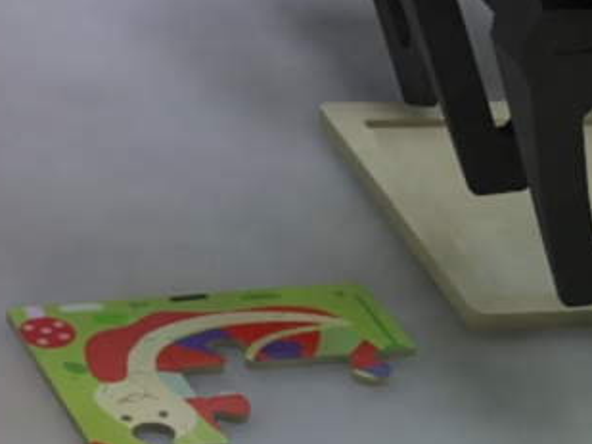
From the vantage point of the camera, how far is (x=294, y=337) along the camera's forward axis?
2.026 ft

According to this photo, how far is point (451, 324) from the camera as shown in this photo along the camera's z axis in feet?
2.104

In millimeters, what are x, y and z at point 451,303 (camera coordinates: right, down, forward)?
(36, 19, 650)

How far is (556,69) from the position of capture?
0.544 m

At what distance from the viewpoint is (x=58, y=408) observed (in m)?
0.581

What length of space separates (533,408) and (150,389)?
3.41 inches

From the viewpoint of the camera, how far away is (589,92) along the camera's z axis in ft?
1.812

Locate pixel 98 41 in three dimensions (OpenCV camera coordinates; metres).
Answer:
(-0.052, -0.048, 0.744)

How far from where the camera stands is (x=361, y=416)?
59.9 centimetres

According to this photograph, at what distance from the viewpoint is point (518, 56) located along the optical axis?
21.56 inches

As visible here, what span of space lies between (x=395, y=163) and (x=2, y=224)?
4.31 inches

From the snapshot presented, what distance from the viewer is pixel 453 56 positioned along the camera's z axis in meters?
0.623

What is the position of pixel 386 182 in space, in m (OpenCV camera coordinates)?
(0.022, -0.010, 0.687)

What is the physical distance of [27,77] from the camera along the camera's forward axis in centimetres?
71.7

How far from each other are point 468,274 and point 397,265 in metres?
0.019
